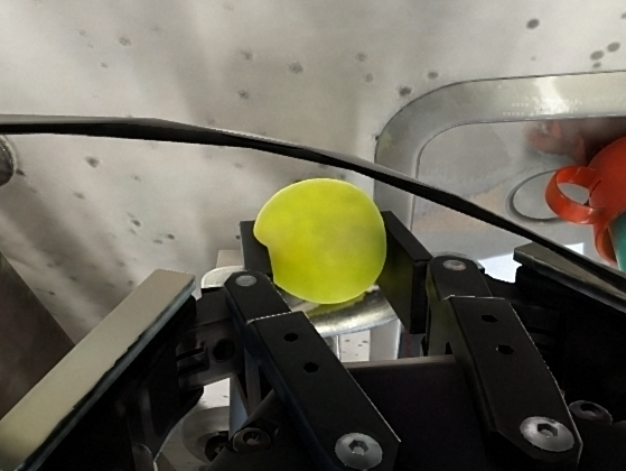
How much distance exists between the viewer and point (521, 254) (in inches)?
5.17

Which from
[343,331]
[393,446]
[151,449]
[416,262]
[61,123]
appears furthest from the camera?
[343,331]

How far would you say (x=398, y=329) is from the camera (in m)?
0.27

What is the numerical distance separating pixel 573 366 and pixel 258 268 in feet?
0.23

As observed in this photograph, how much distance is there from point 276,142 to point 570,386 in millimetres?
94

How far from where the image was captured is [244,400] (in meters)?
0.12

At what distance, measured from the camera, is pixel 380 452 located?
7.4 cm

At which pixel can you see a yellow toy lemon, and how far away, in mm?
(332,246), 142 mm

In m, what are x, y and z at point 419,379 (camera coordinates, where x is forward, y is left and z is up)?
(0.097, -0.017, -0.024)

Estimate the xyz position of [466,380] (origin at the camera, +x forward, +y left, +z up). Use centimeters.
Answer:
(9.6, -2.5, -2.4)

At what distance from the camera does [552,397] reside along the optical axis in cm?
8.6

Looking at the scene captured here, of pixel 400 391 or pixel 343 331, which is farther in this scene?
pixel 343 331

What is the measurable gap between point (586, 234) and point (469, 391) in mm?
260

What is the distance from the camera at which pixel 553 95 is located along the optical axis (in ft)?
0.54

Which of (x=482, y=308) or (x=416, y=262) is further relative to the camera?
(x=416, y=262)

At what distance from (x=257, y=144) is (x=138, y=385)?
0.05m

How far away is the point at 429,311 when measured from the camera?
0.452 ft

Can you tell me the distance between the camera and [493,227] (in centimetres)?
31.9
